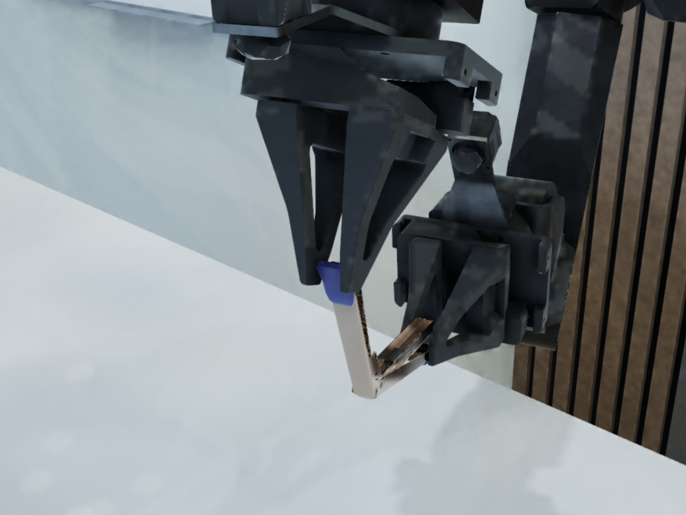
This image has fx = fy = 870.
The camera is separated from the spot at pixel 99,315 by 82.8 cm.
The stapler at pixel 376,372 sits 42.5 cm from the camera.
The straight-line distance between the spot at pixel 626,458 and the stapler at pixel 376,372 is 28.1 cm.
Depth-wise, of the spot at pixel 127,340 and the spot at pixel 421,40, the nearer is the spot at pixel 421,40.
